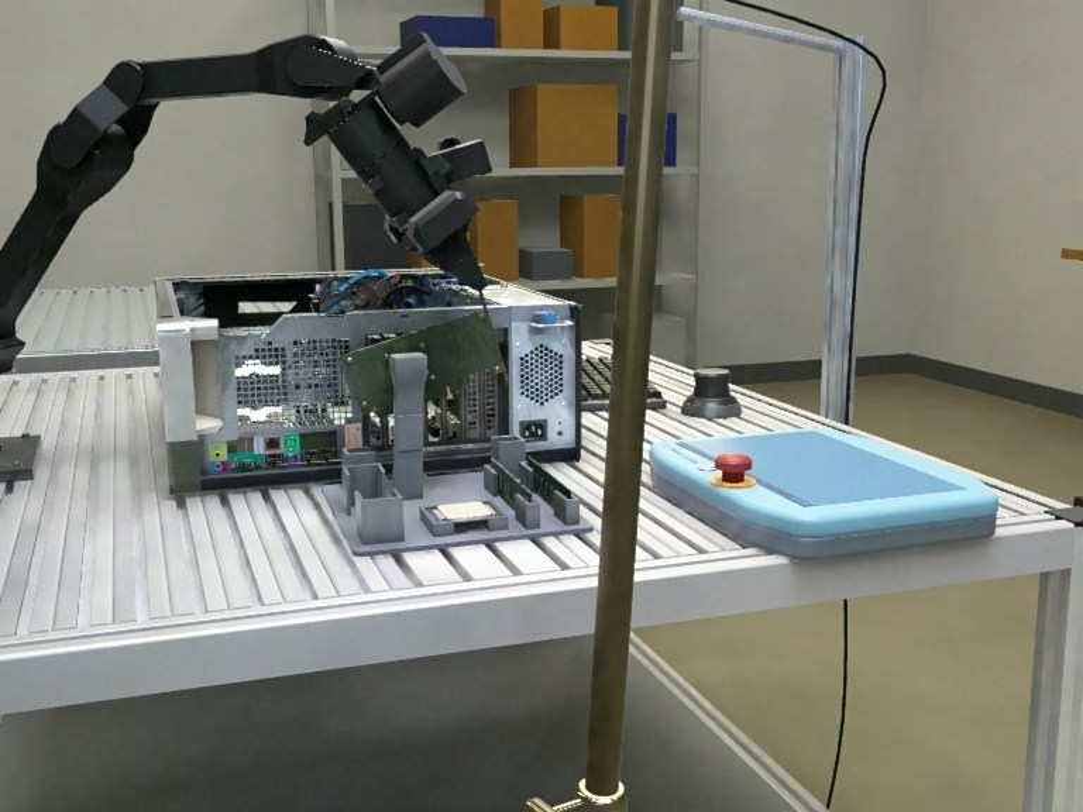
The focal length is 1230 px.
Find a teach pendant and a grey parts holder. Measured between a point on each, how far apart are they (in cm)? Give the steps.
Teach pendant: at (818, 509), depth ≈ 99.6 cm
Grey parts holder: at (387, 519), depth ≈ 101.9 cm
Offset across the image ≈ 35.2 cm
Depth offset = 101.9 - 99.6 = 2.3 cm
Straight-line distance = sqrt(offset across the image^2 + depth offset^2) = sqrt(35.2^2 + 2.3^2) = 35.3 cm
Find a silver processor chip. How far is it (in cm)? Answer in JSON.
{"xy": [463, 513], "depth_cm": 105.8}
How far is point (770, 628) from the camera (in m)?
2.61
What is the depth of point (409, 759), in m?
1.74
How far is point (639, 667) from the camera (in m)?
2.04
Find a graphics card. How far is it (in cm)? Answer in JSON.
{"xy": [450, 355], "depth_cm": 118.8}
